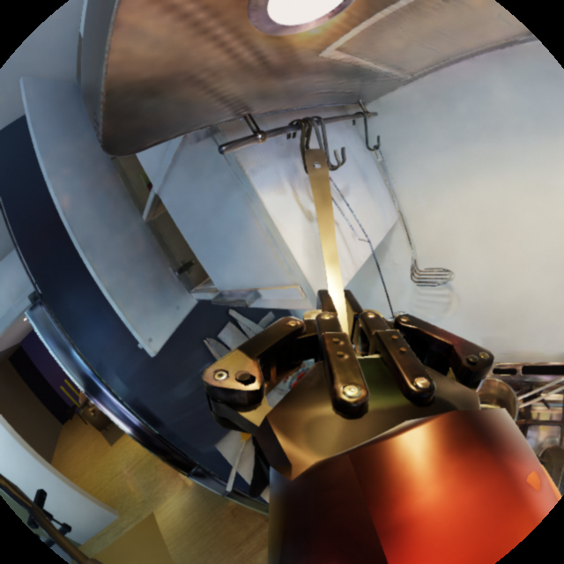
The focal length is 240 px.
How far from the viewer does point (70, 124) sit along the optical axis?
466mm

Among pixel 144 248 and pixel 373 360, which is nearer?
pixel 373 360

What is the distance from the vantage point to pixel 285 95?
0.628 feet

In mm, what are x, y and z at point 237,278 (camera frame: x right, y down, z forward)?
(-86, -8, 464)

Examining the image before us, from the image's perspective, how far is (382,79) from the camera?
0.793 feet

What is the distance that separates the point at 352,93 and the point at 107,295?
0.661 meters

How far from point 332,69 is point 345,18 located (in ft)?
0.290

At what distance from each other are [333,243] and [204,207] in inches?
11.24

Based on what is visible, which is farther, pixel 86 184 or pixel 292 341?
pixel 86 184

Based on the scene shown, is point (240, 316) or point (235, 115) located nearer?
point (235, 115)

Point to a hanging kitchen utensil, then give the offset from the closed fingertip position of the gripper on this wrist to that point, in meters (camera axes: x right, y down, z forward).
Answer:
(395, 195), offset (0.158, -0.164, 0.199)

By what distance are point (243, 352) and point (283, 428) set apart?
3.8 cm

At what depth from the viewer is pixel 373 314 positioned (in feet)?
0.401

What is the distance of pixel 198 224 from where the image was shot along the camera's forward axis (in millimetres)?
439

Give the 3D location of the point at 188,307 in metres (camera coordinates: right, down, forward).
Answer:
(-0.314, 0.084, 0.770)

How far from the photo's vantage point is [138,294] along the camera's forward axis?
59.4 cm

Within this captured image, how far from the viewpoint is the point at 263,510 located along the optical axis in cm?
94.7

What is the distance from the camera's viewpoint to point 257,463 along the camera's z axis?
622 millimetres
